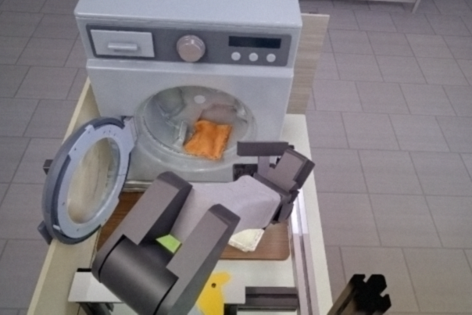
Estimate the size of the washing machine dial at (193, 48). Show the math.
Actual size ≈ 5.0 cm
Edge pixels: (176, 48), (205, 48)
Apparent size = 205 - 176 = 29 px
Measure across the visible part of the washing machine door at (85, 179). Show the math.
Actual size ≈ 23.9 cm
Edge pixels: (64, 243), (107, 116)
Apparent size = √((107 - 64)² + (243 - 116)²) = 134 px
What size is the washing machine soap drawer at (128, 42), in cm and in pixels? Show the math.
Actual size ≈ 10.0 cm
Edge pixels: (93, 41), (153, 44)
Apparent size = √((153 - 93)² + (44 - 41)²) = 60 px
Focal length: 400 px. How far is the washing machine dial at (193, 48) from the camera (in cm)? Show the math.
Distance from the camera = focal length × actual size / apparent size = 400 × 5.0 / 29 = 69.0 cm
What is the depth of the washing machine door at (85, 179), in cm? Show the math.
Distance from the camera = focal length × actual size / apparent size = 400 × 23.9 / 134 = 71.3 cm
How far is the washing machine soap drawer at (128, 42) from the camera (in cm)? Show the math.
Distance from the camera = focal length × actual size / apparent size = 400 × 10.0 / 60 = 66.7 cm
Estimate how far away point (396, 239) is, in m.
1.934
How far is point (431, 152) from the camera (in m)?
2.320
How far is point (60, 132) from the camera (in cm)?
222.4
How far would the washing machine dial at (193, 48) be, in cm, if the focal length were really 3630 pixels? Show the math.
Distance from the camera = focal length × actual size / apparent size = 3630 × 5.0 / 29 = 625.9 cm
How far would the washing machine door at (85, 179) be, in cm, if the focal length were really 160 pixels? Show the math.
Distance from the camera = focal length × actual size / apparent size = 160 × 23.9 / 134 = 28.5 cm
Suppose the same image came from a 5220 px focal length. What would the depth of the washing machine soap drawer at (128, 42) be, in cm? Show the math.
Distance from the camera = focal length × actual size / apparent size = 5220 × 10.0 / 60 = 870.0 cm
